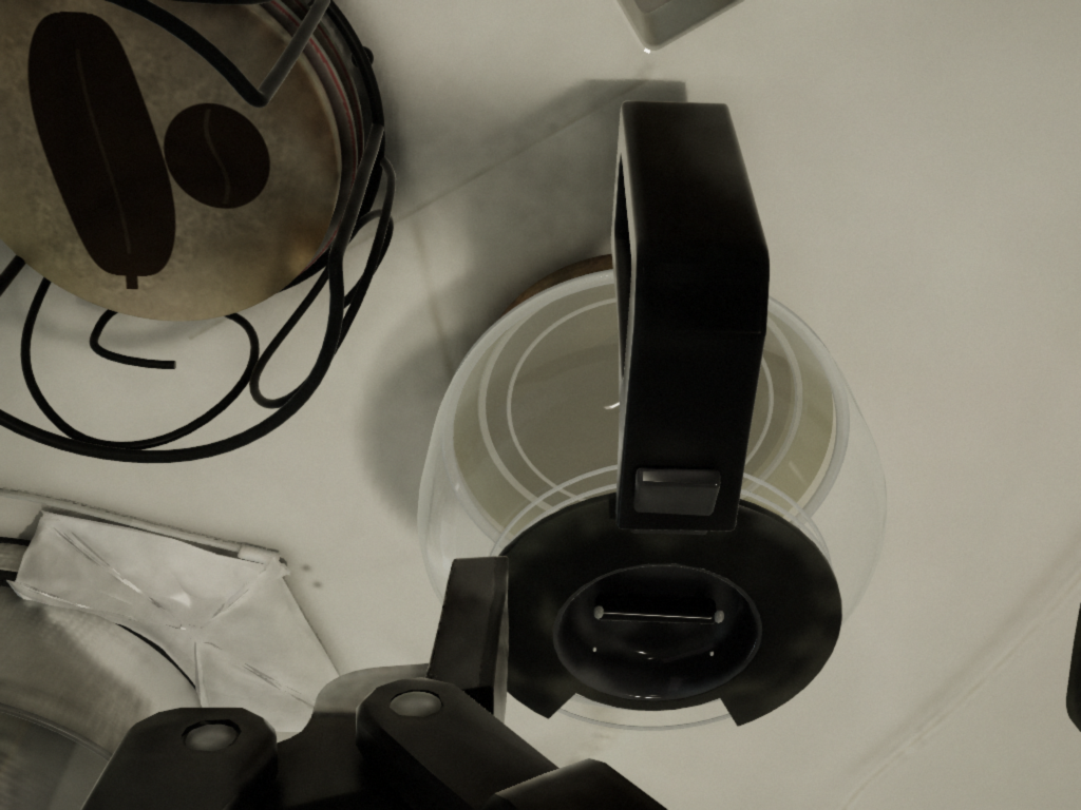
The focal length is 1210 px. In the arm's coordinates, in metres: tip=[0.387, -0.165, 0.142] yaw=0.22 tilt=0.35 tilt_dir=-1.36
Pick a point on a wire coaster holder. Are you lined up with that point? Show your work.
Wire coaster holder: pixel (363, 55)
Where the gripper would land: (710, 297)
Error right in the image ≈ -0.081 m
Error up in the image ≈ 0.012 m
Image right, in the arm's axes = (cos(yaw), sin(yaw)) = (cos(0.22), sin(0.22)) = (0.976, 0.218)
Image up, in the arm's axes = (-sin(yaw), cos(yaw)) = (-0.218, 0.976)
Move = error right × image right + error up × image up = -0.081 × (0.976, 0.218) + 0.012 × (-0.218, 0.976) = (-0.082, -0.006) m
Goal = tip + move = (0.387, -0.165) + (-0.082, -0.006) = (0.305, -0.171) m
Distance to move = √((-0.082)² + (-0.006)²) = 0.082 m
Lined up (within 0.02 m)? 0.082 ≥ 0.02, so no
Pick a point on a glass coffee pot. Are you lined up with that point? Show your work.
Glass coffee pot: pixel (731, 489)
Where the gripper would land: (710, 297)
Error right in the image ≈ 0.010 m
Error up in the image ≈ -0.047 m
Image right, in the arm's axes = (cos(yaw), sin(yaw)) = (cos(0.22), sin(0.22)) = (0.976, 0.218)
Image up, in the arm's axes = (-sin(yaw), cos(yaw)) = (-0.218, 0.976)
Move = error right × image right + error up × image up = 0.010 × (0.976, 0.218) + (-0.047) × (-0.218, 0.976) = (0.020, -0.044) m
Goal = tip + move = (0.387, -0.165) + (0.020, -0.044) = (0.407, -0.209) m
Distance to move = √(0.020² + (-0.044)²) = 0.048 m
Lined up (within 0.02 m)? 0.048 ≥ 0.02, so no
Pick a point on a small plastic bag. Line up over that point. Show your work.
Small plastic bag: pixel (79, 567)
Where the gripper would land: (710, 297)
Error right in the image ≈ -0.190 m
Error up in the image ≈ -0.170 m
Image right, in the arm's axes = (cos(yaw), sin(yaw)) = (cos(0.22), sin(0.22)) = (0.976, 0.218)
Image up, in the arm's axes = (-sin(yaw), cos(yaw)) = (-0.218, 0.976)
Move = error right × image right + error up × image up = -0.190 × (0.976, 0.218) + (-0.170) × (-0.218, 0.976) = (-0.148, -0.207) m
Goal = tip + move = (0.387, -0.165) + (-0.148, -0.207) = (0.239, -0.372) m
Distance to move = √((-0.148)² + (-0.207)²) = 0.254 m
Lined up before the move (within 0.02 m)? 0.254 ≥ 0.02, so no
